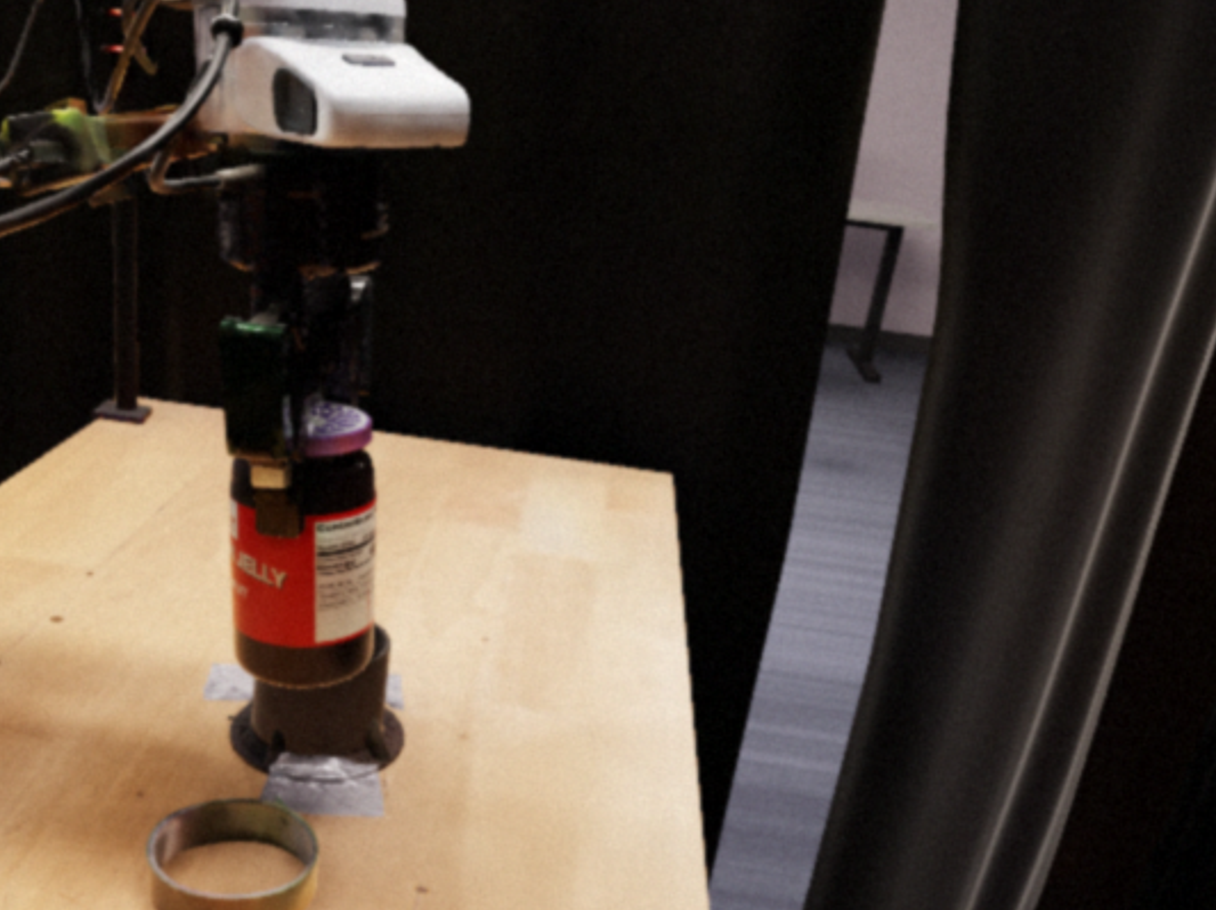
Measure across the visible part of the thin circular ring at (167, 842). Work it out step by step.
True span ~ 8.0 cm
Opposite edges: (148, 878), (316, 859)
Span in pixels = sqrt((316 - 148)**2 + (878 - 859)**2) = 169 px
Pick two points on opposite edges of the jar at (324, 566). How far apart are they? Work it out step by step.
True span ~ 7.1 cm
Opposite edges: (230, 566), (375, 566)
Span in pixels = 375 - 230 = 145 px
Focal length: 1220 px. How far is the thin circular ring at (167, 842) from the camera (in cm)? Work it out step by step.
Depth = focal length * true span / span in pixels = 1220 * 8.0 / 169 = 57.8 cm
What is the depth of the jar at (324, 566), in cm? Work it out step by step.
Depth = focal length * true span / span in pixels = 1220 * 7.1 / 145 = 59.7 cm
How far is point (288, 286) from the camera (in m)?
0.523
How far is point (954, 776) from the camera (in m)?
1.076
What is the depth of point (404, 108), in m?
0.461
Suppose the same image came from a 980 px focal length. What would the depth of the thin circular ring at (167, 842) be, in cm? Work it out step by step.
Depth = focal length * true span / span in pixels = 980 * 8.0 / 169 = 46.4 cm
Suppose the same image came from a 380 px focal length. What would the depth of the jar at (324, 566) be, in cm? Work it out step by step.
Depth = focal length * true span / span in pixels = 380 * 7.1 / 145 = 18.6 cm
